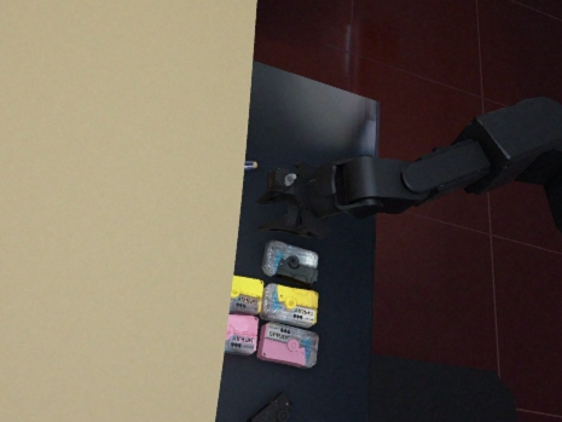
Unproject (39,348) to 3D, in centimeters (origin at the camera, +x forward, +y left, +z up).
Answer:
(37.6, 15.3, -8.7)

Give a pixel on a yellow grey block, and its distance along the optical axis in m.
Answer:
(285, 306), 0.954 m

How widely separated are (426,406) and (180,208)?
51.81 inches

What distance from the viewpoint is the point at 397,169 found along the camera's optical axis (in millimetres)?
822

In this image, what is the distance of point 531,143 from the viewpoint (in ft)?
2.863

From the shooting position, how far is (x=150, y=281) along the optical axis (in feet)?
1.375

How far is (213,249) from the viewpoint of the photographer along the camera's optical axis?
446 millimetres

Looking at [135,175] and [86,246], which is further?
[135,175]

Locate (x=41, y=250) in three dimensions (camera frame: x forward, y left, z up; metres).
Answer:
(0.398, 0.161, -0.027)

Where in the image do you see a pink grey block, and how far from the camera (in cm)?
[290,350], 92.9 cm

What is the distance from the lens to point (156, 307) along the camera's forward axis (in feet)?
1.359

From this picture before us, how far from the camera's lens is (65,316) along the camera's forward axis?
0.389 metres

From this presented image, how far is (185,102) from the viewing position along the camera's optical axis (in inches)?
19.00

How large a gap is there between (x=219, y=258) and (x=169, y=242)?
0.039 metres

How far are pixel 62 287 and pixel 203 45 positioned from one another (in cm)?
23.7

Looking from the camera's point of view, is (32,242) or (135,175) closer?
(32,242)

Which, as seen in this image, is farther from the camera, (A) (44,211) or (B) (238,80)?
(B) (238,80)

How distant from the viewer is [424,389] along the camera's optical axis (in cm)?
159.2

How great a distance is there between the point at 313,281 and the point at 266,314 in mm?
103
